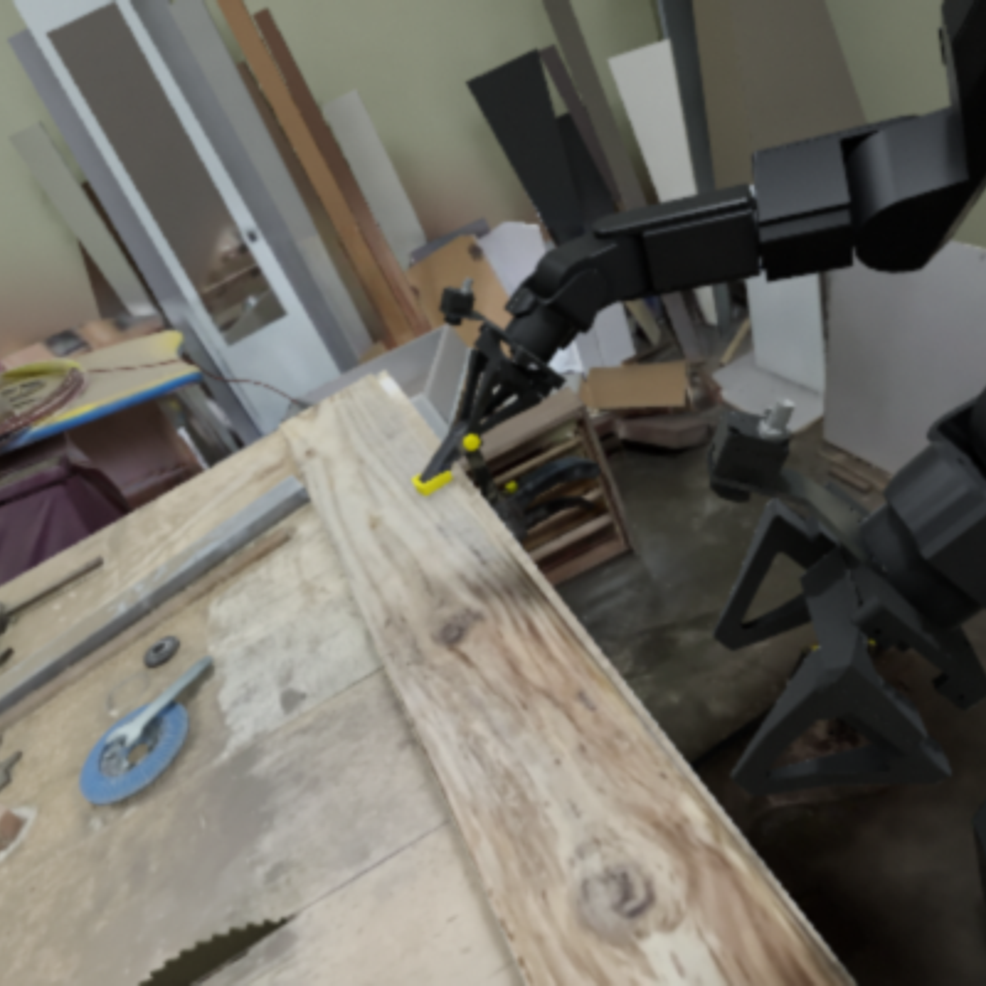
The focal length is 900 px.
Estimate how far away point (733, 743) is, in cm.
165.1
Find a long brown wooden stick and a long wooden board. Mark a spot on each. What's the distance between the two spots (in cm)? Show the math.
Long brown wooden stick: at (250, 558), depth ~ 99.4 cm
Long wooden board: at (501, 725), depth ~ 64.7 cm
Difference in the image plane ~ 28.1 cm
Depth difference = 99.4 - 64.7 = 34.7 cm
Distance = sqrt(difference in the image plane**2 + depth difference**2) = sqrt(28.1**2 + 34.7**2) = 44.7 cm
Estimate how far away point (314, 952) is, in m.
0.59
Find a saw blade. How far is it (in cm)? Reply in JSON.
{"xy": [237, 937], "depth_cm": 60.6}
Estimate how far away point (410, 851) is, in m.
0.62
